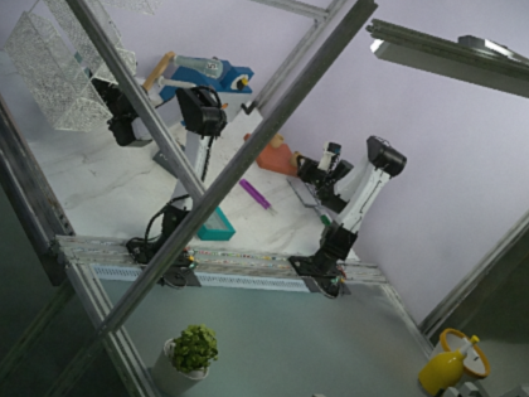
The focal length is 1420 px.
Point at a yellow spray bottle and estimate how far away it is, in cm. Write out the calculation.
Position in the image: (447, 366)
Endpoints: (425, 389), (477, 337)
Size in pixels = √((477 - 425)² + (389 - 337)²) = 74 px
True size ≈ 20.6 cm
Depth = focal length · true size / size in pixels = 1420 · 20.6 / 74 = 395.3 cm
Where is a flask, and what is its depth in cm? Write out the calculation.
Position in the image: (213, 71)
Endpoints: (176, 59), (222, 71)
Size in pixels = √((222 - 176)² + (71 - 59)²) = 48 px
True size ≈ 13.7 cm
Depth = focal length · true size / size in pixels = 1420 · 13.7 / 48 = 405.3 cm
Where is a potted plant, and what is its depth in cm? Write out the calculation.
Position in the image: (189, 363)
Endpoints: (155, 382), (214, 337)
Size in pixels = √((214 - 155)² + (382 - 337)²) = 74 px
True size ≈ 16.7 cm
Depth = focal length · true size / size in pixels = 1420 · 16.7 / 74 = 320.5 cm
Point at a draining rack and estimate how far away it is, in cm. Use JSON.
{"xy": [155, 77], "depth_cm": 400.0}
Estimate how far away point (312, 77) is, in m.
2.939
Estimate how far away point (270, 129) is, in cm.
299.3
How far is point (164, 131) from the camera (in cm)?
324.4
